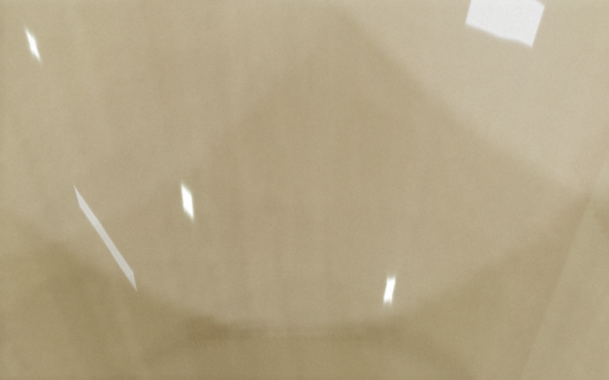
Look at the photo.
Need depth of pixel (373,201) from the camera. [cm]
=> 7.6
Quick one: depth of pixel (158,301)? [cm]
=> 8.3
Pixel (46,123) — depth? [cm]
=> 6.3
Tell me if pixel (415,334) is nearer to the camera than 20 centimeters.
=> Yes.
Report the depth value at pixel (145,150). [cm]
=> 7.1
